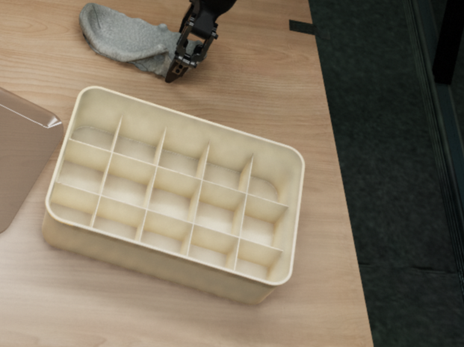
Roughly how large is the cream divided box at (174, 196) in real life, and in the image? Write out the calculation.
Physical size ≈ 30.0 cm
Opposite edges: (57, 160), (296, 234)
Size in the image = √((296 − 57)² + (234 − 160)²) = 250 px
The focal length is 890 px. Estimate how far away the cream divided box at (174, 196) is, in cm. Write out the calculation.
Distance from the camera = focal length × physical size / size in the image = 890 × 30.0 / 250 = 106.8 cm
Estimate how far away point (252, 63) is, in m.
1.248
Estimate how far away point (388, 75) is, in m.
2.186
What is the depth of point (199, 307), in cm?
103.2
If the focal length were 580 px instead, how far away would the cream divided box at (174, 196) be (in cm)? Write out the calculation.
Distance from the camera = focal length × physical size / size in the image = 580 × 30.0 / 250 = 69.6 cm
